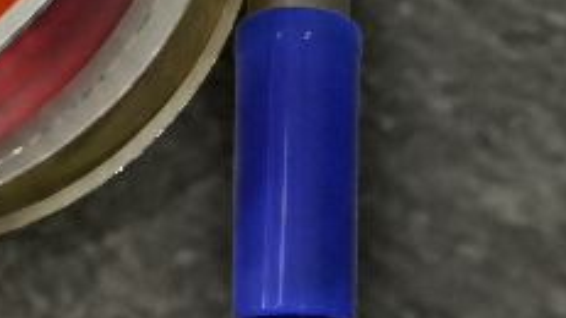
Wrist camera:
In camera coordinates, the surface at (243, 133) has a depth of 0.168 m.
In camera coordinates, the surface at (62, 157) has a depth of 0.173 m.
The distance between the lens and the surface at (135, 209) is 0.183 m.
The depth of the surface at (503, 33) is 0.184 m.
The distance between the lens and the surface at (84, 72) is 0.166 m.
The distance from the camera to the surface at (393, 86) is 0.183 m.
